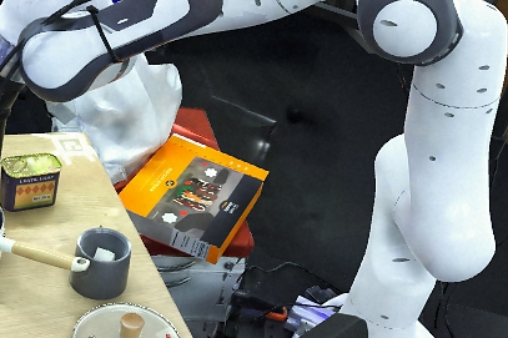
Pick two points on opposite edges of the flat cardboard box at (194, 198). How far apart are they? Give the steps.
Actual size ~ 26.1 cm
Edges: (137, 174), (244, 219)
Size in the image = sqrt((244 - 137)**2 + (219 - 174)**2) = 116 px
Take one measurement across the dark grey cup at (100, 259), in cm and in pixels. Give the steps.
Actual size ~ 11.8 cm
Edges: (94, 299), (106, 228)
Size in the image = sqrt((106 - 94)**2 + (299 - 228)**2) = 72 px
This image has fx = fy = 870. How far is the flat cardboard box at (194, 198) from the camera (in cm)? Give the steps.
Depth = focal length * actual size / size in the image = 870 * 26.1 / 116 = 195.8 cm
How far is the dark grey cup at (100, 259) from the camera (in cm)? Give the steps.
Depth = focal length * actual size / size in the image = 870 * 11.8 / 72 = 142.6 cm
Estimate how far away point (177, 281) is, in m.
1.959
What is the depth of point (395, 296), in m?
1.245
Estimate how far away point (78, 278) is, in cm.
139.9
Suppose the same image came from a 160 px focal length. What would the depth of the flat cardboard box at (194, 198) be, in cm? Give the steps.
Depth = focal length * actual size / size in the image = 160 * 26.1 / 116 = 36.0 cm
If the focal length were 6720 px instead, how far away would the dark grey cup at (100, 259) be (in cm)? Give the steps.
Depth = focal length * actual size / size in the image = 6720 * 11.8 / 72 = 1101.3 cm
